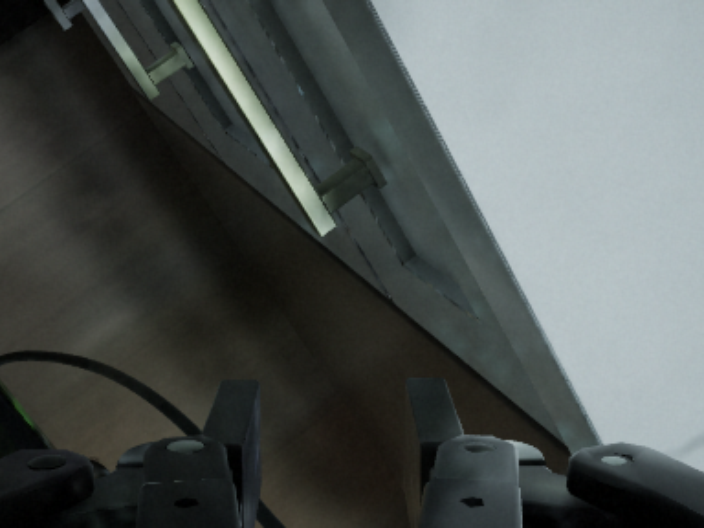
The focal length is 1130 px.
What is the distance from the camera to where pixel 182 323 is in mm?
1256

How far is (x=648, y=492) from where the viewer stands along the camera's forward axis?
145 millimetres

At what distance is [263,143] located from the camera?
0.386 meters

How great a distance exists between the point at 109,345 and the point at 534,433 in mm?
849

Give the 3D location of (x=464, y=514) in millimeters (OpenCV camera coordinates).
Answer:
(13, 28, 127)

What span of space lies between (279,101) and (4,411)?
0.691 meters

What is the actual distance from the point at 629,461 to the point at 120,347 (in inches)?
44.10

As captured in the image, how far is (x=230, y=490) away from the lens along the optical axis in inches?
5.31

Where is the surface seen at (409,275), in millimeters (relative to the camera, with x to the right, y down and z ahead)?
(24, 5, 475)

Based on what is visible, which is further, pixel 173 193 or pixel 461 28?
pixel 173 193

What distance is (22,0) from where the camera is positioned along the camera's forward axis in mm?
1068

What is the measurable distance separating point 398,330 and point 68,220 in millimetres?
670

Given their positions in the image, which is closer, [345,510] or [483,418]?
[483,418]

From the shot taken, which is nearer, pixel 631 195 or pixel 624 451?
pixel 624 451

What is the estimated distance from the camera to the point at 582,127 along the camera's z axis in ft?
0.862

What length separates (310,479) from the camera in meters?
1.398

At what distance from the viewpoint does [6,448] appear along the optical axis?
1076 mm
